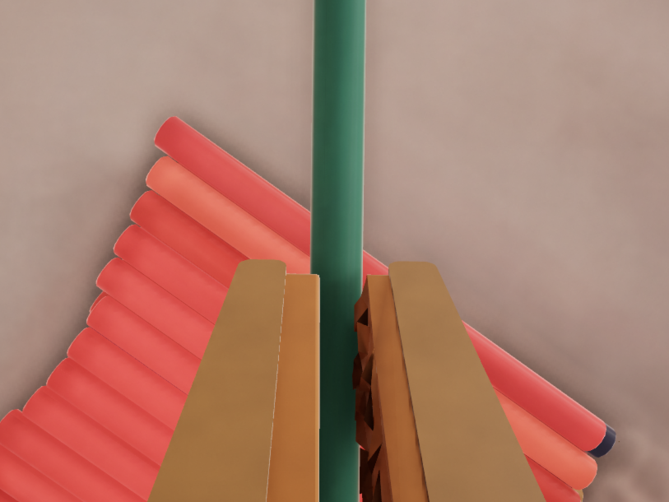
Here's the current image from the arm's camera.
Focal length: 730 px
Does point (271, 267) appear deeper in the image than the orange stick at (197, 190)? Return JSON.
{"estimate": false}

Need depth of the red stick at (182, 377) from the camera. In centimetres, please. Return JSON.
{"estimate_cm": 10.0}

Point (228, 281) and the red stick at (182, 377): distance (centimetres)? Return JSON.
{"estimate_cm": 1.5}

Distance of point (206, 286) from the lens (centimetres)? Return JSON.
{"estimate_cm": 10.0}

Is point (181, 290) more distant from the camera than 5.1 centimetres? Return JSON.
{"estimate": true}

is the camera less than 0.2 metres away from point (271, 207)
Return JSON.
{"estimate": true}

